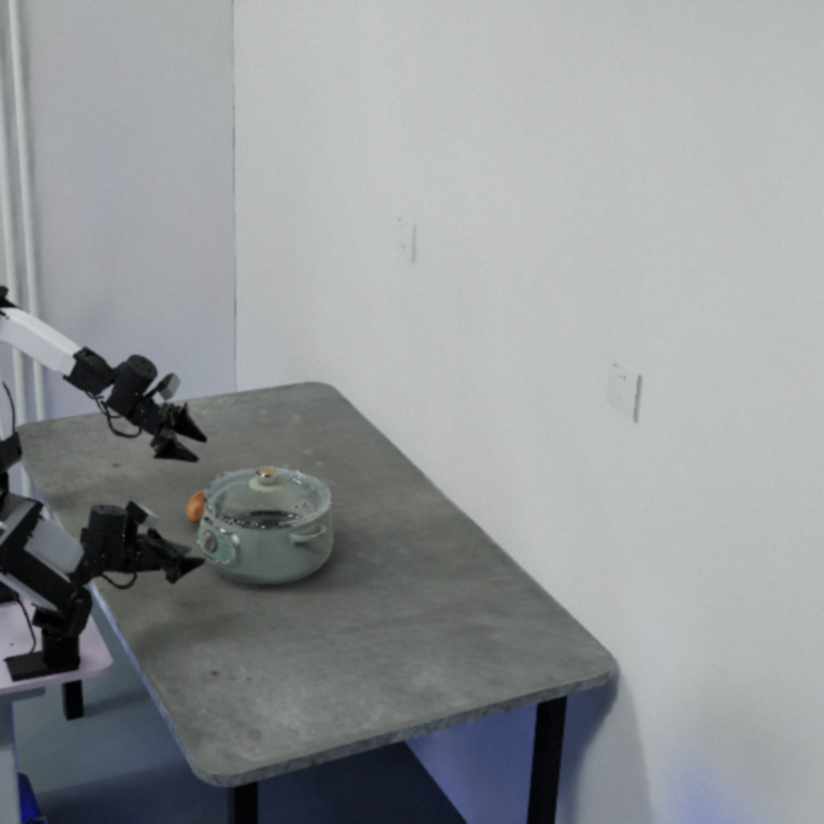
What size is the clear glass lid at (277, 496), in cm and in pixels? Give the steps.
True size ≈ 23.5 cm
Edges: (204, 496), (330, 496)
Size in the image = 330 − 204 = 126 px
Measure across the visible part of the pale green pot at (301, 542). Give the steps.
True size ≈ 25.0 cm
Edges: (198, 544), (332, 542)
Size in the image = √((332 − 198)² + (544 − 542)²) = 134 px
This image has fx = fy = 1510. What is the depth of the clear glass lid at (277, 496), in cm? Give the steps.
Depth = focal length × true size ÷ size in the image = 1510 × 23.5 ÷ 126 = 281.6 cm
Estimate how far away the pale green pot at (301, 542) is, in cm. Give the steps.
Depth = focal length × true size ÷ size in the image = 1510 × 25.0 ÷ 134 = 281.7 cm
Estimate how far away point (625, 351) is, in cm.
254.5
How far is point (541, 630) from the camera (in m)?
2.78
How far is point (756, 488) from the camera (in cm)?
228.6
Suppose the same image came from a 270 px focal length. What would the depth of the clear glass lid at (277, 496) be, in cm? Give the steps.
Depth = focal length × true size ÷ size in the image = 270 × 23.5 ÷ 126 = 50.4 cm
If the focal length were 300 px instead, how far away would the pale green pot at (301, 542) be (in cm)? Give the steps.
Depth = focal length × true size ÷ size in the image = 300 × 25.0 ÷ 134 = 56.0 cm
